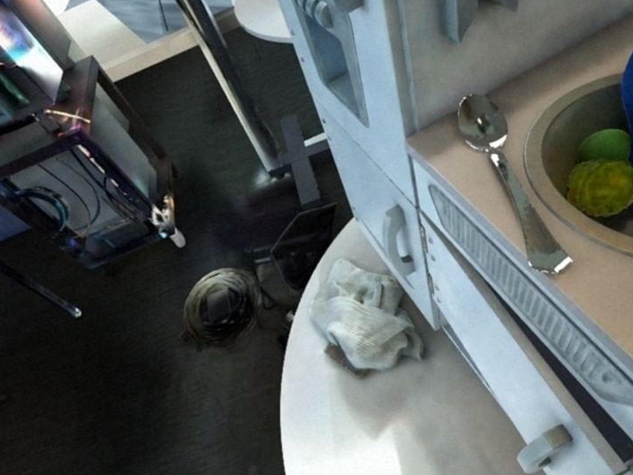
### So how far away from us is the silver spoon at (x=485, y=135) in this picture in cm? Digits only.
30.3

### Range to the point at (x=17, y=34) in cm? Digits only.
139.2

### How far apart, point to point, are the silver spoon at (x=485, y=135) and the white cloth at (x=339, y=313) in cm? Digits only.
46.6

